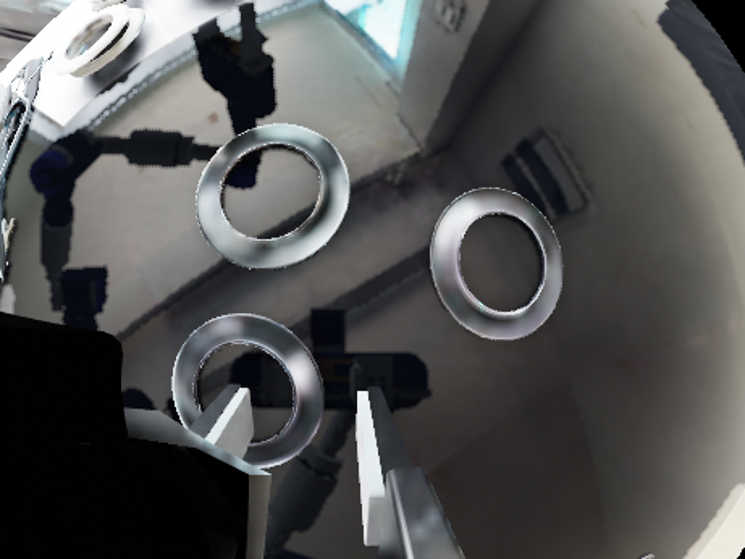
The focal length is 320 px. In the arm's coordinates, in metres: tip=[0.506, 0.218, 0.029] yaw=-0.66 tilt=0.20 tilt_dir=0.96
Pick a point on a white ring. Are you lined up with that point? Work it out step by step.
White ring: at (112, 33)
Going straight down, the gripper lands at: (309, 397)
Error right in the picture ≈ -0.130 m
Error up in the picture ≈ 0.204 m
Picture right, in the arm's axes = (cos(yaw), sin(yaw)) = (cos(-0.66), sin(-0.66)) = (0.790, -0.613)
Picture up, in the arm's axes = (-sin(yaw), cos(yaw)) = (0.613, 0.790)
Move = error right * picture right + error up * picture up = -0.130 * (0.790, -0.613) + 0.204 * (0.613, 0.790) = (0.022, 0.241) m
New position = tip + move = (0.506, 0.218) + (0.022, 0.241) = (0.528, 0.459) m
Length of the move = sqrt(0.022^2 + 0.241^2) = 0.242 m
Lined up (within 0.02 m)? 0.242 >= 0.02, so no
